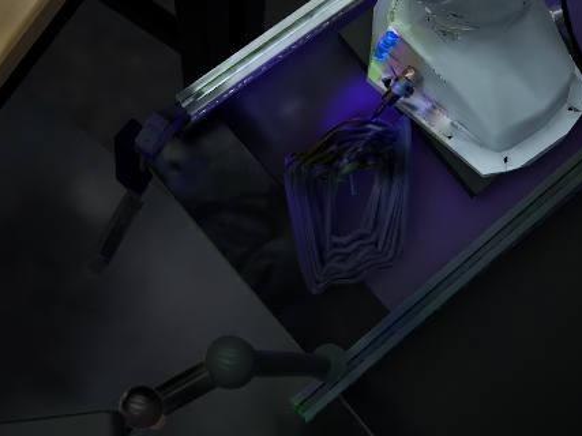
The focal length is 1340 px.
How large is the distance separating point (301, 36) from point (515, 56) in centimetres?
20.5

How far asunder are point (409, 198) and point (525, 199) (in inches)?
4.26

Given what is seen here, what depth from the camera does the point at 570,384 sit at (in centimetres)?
124.9

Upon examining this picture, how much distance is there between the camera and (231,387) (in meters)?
0.91

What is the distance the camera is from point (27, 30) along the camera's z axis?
3.515 feet

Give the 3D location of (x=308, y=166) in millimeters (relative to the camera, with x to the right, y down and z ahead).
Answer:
(16, -46, 1219)

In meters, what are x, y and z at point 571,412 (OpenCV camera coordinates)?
(0.260, 0.180, 1.244)

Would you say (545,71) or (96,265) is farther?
(96,265)

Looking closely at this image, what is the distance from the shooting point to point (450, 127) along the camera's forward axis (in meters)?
1.25

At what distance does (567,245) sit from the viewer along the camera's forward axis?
127.8cm

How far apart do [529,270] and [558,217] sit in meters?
0.06

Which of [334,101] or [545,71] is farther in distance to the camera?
[334,101]

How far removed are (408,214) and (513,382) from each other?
0.18 metres

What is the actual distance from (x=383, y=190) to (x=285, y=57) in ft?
0.55

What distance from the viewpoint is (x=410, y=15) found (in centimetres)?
116.7

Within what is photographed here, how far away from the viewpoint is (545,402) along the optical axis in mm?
1245

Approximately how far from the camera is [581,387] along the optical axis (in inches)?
49.17

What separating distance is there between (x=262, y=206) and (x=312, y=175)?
0.251 ft

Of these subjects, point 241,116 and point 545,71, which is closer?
point 545,71

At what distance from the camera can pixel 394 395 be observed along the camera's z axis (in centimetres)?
124.2

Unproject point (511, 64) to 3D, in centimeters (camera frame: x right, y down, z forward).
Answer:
(19.3, -13.4, 117.6)
